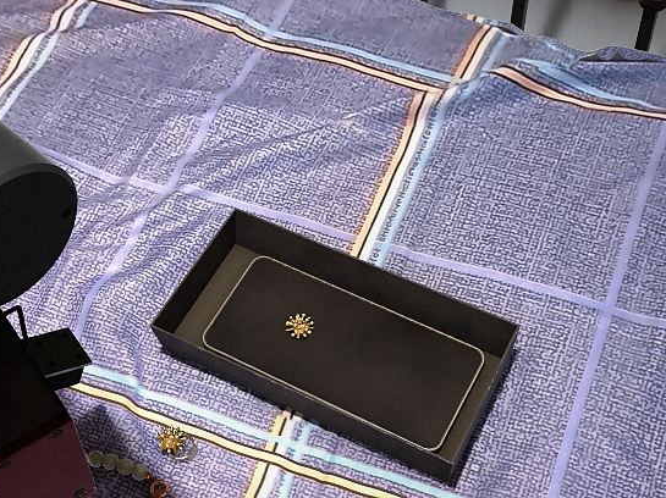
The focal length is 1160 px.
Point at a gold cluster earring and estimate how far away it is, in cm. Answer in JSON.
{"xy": [168, 438], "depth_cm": 69.3}
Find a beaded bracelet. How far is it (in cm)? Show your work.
Pixel: (127, 466)
Opposite edges: (91, 451), (168, 491)
Apparent size = √((168 - 91)² + (491 - 451)²) = 87 px
Actual size ≈ 5.2 cm
Distance from the camera = focal length · actual size / apparent size = 1160 · 5.2 / 87 = 69.3 cm
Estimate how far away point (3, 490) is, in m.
0.511
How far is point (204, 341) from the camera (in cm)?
73.0
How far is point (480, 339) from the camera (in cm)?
71.5
